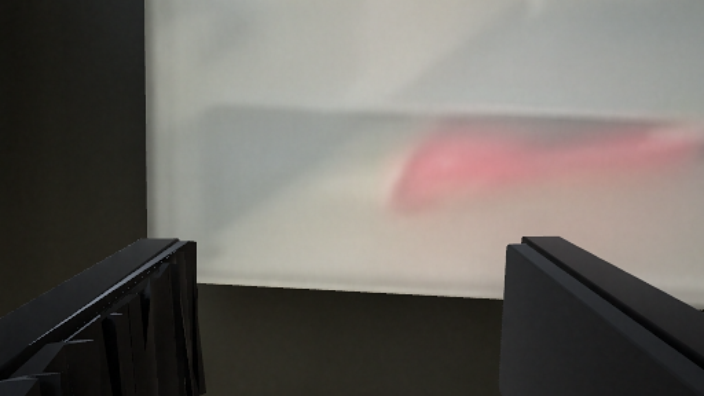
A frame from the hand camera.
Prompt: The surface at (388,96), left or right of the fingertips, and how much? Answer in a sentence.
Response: I need to move sideways to line up with the surface at (388,96), and the move is 11 millimeters right.

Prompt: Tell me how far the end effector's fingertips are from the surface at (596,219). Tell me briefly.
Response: The surface at (596,219) sits 86 millimeters from the gripper's fingertips.

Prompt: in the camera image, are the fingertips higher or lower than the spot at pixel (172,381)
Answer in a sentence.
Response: The fingertips are higher in the camera image.

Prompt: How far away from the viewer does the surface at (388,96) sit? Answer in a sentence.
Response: From the look of it, the surface at (388,96) is 126 millimeters from the camera.

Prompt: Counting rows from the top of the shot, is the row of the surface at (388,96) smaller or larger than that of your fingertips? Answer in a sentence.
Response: The row number is smaller for the surface at (388,96).

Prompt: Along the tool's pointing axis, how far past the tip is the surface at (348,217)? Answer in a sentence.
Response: Along the gripper's pointing direction, the surface at (348,217) lies ahead of the fingertips by 52 millimeters.

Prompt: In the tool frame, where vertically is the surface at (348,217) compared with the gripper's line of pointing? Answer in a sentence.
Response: Aligning the fingers with the surface at (348,217), as seen in the wrist camera, takes a vertical move of 6 millimeters up.

